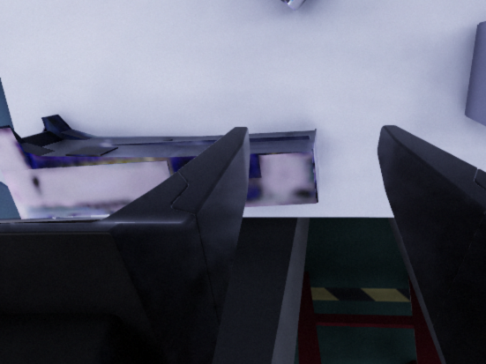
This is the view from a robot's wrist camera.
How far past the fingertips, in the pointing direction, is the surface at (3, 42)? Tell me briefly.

Approximately 10.6 cm.

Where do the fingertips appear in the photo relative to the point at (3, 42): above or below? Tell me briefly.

In the photo, the fingertips are below the point at (3, 42).

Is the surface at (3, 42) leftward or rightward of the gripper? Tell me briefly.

Left, no doubt.

